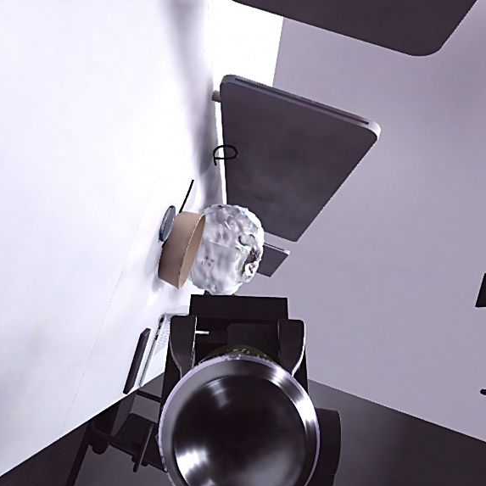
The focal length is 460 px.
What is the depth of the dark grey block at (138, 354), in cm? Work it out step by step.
True size ~ 16.3 cm
Edge pixels: (126, 394), (147, 327)
Size in pixels = sqrt((147 - 126)**2 + (394 - 327)**2) = 70 px
Depth = focal length * true size / size in pixels = 460 * 16.3 / 70 = 107.1 cm
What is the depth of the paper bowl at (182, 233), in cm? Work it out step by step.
True size ~ 16.9 cm
Edge pixels: (168, 284), (192, 212)
Size in pixels = sqrt((192 - 168)**2 + (284 - 212)**2) = 76 px
Depth = focal length * true size / size in pixels = 460 * 16.9 / 76 = 102.3 cm
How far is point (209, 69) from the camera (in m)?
0.865
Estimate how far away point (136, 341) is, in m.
1.055
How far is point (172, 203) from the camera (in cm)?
93.6
